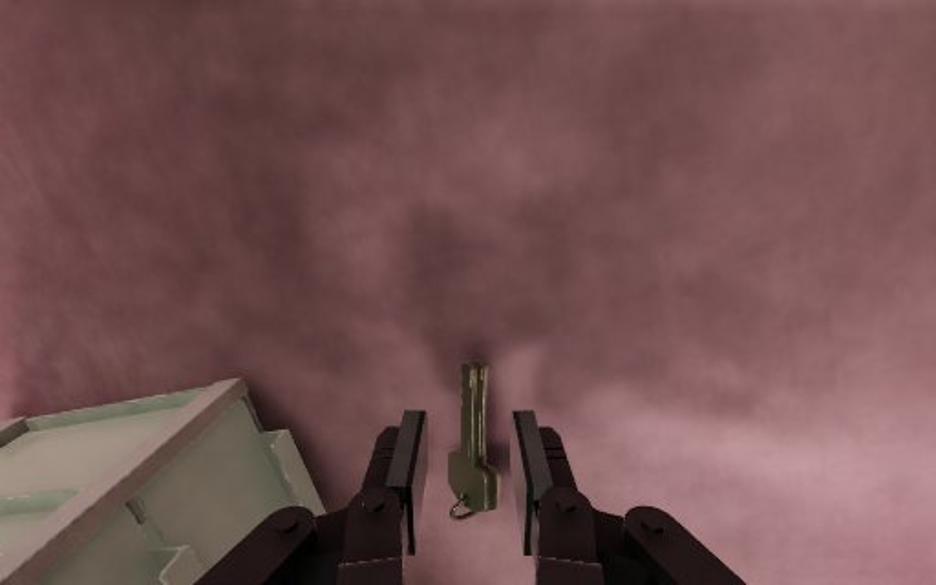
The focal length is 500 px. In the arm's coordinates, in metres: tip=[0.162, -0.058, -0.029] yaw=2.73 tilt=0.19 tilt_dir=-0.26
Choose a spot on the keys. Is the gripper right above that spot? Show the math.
Keys: pixel (465, 479)
Going straight down, the gripper lands at: (481, 406)
Error right in the image ≈ -0.006 m
Error up in the image ≈ -0.032 m
Image right, in the arm's axes = (cos(yaw), sin(yaw)) = (cos(2.73), sin(2.73)) = (-0.916, 0.400)
Image up, in the arm's axes = (-sin(yaw), cos(yaw)) = (-0.400, -0.916)
Move = error right × image right + error up × image up = -0.006 × (-0.916, 0.400) + (-0.032) × (-0.400, -0.916) = (0.018, 0.027) m
New position = tip + move = (0.162, -0.058) + (0.018, 0.027) = (0.180, -0.031) m
Length of the move = √(0.018² + 0.027²) = 0.032 m
Lined up (within 0.02 m)? 0.032 ≥ 0.02, so no
